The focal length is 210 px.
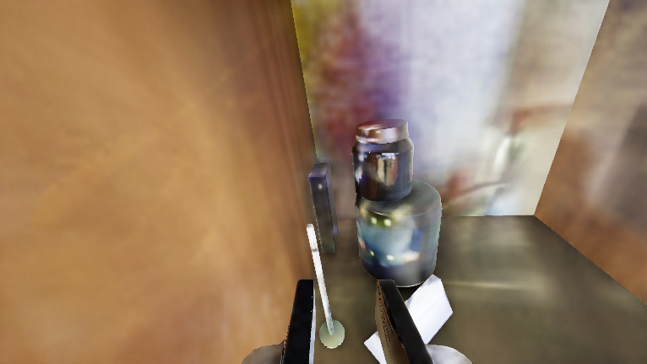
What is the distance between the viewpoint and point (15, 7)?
0.050m

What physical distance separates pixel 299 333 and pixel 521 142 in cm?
36.3

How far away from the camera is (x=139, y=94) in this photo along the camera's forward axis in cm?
7.7

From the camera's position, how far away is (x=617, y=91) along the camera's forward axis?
0.691 ft

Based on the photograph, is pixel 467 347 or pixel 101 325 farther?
pixel 467 347

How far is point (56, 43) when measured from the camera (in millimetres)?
57

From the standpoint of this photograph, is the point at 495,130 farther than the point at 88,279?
Yes

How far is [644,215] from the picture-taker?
194mm

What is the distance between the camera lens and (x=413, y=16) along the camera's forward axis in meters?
0.242

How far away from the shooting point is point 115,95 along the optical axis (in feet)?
0.228

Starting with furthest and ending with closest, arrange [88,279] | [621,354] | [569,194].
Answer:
[569,194], [621,354], [88,279]

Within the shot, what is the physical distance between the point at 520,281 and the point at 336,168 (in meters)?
0.260

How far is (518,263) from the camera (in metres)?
0.252

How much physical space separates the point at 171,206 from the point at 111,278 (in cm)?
2.9

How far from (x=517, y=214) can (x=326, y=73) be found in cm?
36.0

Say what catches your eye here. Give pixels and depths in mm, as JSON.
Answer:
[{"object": "thin rod", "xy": [334, 338], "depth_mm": 203}, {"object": "dark case", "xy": [328, 229], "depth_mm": 290}, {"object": "jar", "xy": [377, 173], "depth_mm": 211}, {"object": "large cylindrical container", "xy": [402, 226], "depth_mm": 205}]

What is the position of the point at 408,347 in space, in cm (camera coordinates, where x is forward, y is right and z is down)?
(5.8, 2.3, 4.6)

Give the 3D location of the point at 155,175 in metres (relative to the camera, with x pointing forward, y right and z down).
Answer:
(0.081, -0.065, -0.003)
